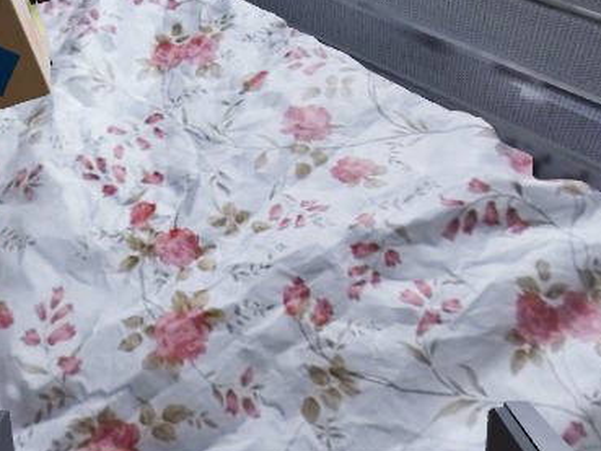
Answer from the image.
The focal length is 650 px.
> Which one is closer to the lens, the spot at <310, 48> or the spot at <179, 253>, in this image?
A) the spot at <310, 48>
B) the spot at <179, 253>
B) the spot at <179, 253>
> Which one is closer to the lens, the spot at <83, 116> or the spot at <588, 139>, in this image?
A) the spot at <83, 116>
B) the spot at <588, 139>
A) the spot at <83, 116>
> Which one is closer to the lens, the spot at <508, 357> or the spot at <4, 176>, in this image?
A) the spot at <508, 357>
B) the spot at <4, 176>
A) the spot at <508, 357>
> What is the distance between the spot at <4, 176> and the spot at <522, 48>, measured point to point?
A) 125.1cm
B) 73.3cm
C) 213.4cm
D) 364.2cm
A) 125.1cm
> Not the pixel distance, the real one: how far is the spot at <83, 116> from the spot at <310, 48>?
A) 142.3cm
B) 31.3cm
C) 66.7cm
B) 31.3cm
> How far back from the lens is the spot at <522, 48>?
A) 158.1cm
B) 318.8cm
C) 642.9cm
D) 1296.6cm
A) 158.1cm
